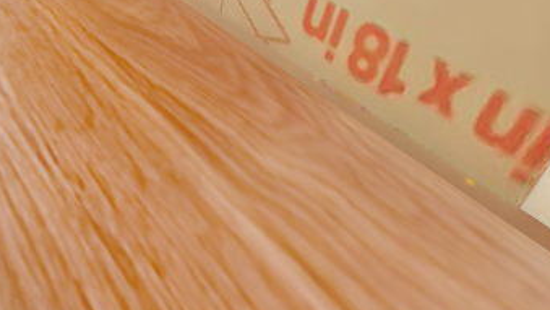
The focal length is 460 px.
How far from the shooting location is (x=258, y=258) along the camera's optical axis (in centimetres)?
18.1

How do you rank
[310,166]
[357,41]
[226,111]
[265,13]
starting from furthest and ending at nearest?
[265,13]
[357,41]
[226,111]
[310,166]

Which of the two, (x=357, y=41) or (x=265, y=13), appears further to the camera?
(x=265, y=13)

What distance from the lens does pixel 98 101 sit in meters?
0.249

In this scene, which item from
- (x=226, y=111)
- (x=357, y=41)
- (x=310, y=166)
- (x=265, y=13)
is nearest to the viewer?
(x=310, y=166)

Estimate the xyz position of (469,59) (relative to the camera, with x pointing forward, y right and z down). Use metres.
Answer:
(0.231, 0.087, -0.044)

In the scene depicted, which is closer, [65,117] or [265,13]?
[65,117]

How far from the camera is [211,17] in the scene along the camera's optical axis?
1.227 ft

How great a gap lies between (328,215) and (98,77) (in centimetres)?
16.2

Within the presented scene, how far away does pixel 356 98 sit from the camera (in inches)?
11.11

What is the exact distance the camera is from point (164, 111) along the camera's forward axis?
0.247 meters

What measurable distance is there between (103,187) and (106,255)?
0.039m

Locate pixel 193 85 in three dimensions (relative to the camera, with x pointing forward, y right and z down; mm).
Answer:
(269, -49, -41)

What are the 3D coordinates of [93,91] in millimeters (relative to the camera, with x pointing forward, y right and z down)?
(256, -106, -37)

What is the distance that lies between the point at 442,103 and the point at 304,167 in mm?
78

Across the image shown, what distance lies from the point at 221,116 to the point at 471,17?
0.411ft

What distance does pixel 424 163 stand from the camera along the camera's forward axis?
0.846 ft

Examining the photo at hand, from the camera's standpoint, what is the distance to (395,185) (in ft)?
0.720

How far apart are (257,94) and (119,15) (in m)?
0.142

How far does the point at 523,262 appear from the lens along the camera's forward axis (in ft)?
0.636

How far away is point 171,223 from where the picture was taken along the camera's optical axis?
0.189 metres
